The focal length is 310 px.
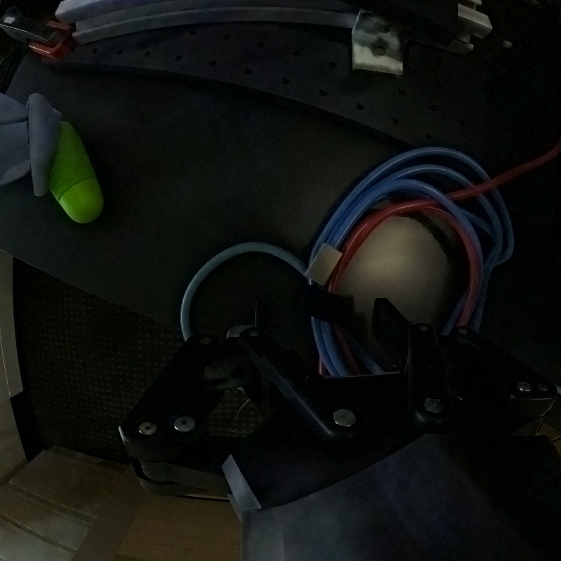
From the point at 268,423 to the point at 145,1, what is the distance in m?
0.24

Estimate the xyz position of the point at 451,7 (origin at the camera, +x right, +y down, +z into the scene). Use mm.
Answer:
(112, -173, 120)

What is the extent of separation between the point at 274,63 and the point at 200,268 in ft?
0.47

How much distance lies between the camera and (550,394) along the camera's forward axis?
2.77 inches

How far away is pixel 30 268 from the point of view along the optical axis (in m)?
0.88

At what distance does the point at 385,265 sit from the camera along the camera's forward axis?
7.58 inches

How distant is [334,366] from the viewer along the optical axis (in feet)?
0.57

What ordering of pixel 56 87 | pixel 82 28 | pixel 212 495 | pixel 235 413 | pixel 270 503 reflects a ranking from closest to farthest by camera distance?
pixel 270 503, pixel 82 28, pixel 56 87, pixel 212 495, pixel 235 413

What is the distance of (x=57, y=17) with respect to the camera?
0.12m

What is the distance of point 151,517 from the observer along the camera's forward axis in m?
0.53

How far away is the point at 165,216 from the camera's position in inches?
7.20

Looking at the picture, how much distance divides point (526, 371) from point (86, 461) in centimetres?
134.9

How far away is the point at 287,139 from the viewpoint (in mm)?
184

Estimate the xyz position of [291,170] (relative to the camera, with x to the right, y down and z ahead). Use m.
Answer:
(0.007, -0.069, 0.185)

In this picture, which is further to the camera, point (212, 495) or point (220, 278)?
point (212, 495)

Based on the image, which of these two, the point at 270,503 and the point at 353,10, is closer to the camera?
the point at 270,503
